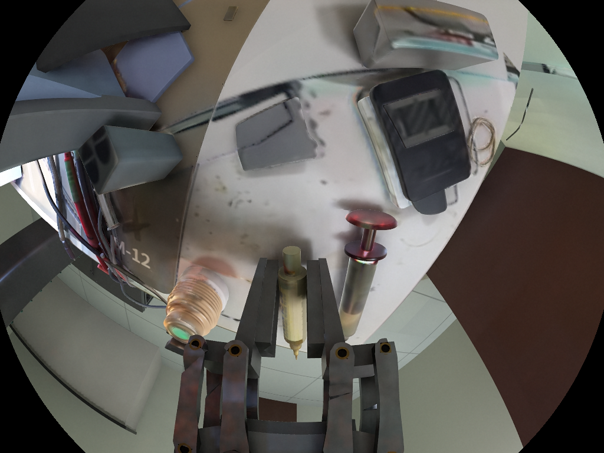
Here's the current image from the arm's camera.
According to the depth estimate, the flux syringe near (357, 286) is 5.5 in from the camera.
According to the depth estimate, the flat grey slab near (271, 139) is 4.5 in from the camera.
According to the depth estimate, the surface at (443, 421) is 34.8 in from the camera.
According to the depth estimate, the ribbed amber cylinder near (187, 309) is 4.9 in from the camera.
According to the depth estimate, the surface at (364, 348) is 3.3 in from the camera.
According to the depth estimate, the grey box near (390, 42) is 2.4 in from the camera.
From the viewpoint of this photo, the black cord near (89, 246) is 5.2 in away.
